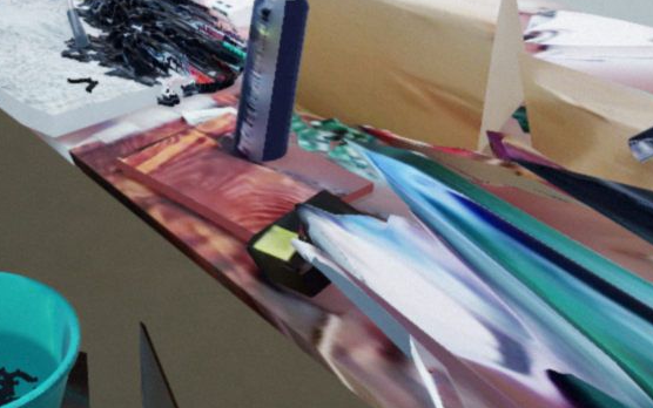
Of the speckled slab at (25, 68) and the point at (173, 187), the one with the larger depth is the speckled slab at (25, 68).
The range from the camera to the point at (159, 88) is 4.8 ft.
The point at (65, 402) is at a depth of 4.2 ft.
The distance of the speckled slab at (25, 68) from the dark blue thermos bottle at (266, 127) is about 1.5 ft.
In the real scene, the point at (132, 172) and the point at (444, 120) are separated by 1.6 ft, point to point.
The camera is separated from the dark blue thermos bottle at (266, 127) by 4.3 ft.
